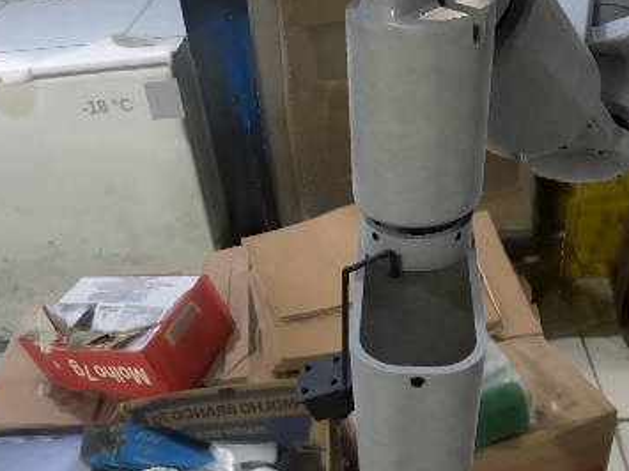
Judge whether the point at column 376, row 333 lies more than 500 mm away from the camera. Yes or no? -> no
Judge whether the red cardboard box at column 178, row 326 lies more than 2000 mm away from the camera. Yes or no? -> no
Judge whether the blue packet at column 103, row 450 lies more than 300 mm away from the camera. Yes or no? -> yes
Judge whether the point at column 195, row 461 lies more than 300 mm away from the camera. Yes or no? -> yes
Judge whether the point at column 622, row 149 lies more than 200 mm away from the camera. Yes or no? -> yes
Judge whether the point at column 582, row 59 lies more than 830 mm away from the camera. Yes or no? -> no
The point at column 569, row 170 and the point at column 186, row 415: which one is nearer to the camera? -> point at column 569, row 170
Estimate how far from the lens the point at column 534, row 62 is. (Unit: mm) Just the number. -> 333
